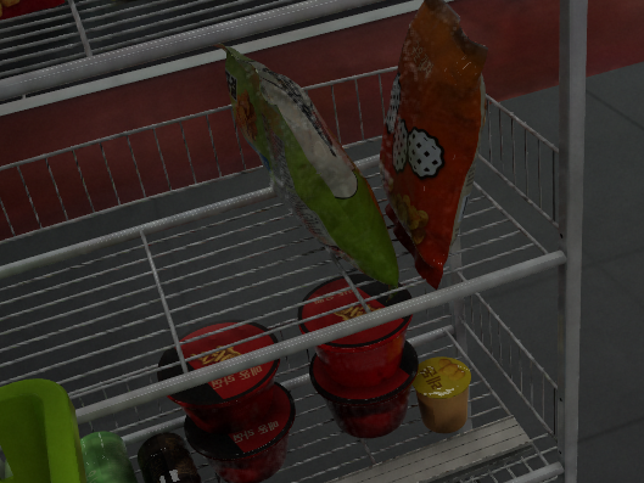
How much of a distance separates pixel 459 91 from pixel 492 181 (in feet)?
4.73

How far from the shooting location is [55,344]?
1.79m

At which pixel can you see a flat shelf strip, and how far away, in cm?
(451, 451), 92.1 cm

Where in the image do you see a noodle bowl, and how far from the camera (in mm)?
(357, 417), 931 mm

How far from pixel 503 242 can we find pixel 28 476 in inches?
58.54

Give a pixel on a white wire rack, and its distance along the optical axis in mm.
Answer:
[572,78], 655 mm

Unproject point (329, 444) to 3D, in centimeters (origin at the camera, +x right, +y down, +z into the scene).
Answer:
(1.2, 34.3, 145.6)

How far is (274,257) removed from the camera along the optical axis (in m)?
1.94

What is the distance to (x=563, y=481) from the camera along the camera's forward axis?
903 millimetres

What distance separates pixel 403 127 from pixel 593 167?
1.45 m

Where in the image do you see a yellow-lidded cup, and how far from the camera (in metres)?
[438, 385], 0.922 metres

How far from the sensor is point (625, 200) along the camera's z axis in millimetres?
1925

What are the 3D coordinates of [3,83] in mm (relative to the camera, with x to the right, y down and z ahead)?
(-195, -97, 524)

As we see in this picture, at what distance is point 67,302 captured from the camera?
1906 millimetres

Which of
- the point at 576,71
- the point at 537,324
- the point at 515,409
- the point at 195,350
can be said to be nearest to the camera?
the point at 576,71

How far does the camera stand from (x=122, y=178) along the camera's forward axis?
2351 mm

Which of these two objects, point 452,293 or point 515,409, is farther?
point 515,409

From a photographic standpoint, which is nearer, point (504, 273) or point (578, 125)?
point (578, 125)

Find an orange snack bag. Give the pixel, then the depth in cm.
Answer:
(436, 134), 69.5 cm

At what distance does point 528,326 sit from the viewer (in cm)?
162.8

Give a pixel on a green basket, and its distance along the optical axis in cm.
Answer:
[18,410], 46.9 cm

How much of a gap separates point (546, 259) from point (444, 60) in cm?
19.8

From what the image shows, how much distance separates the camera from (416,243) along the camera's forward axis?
73.6cm
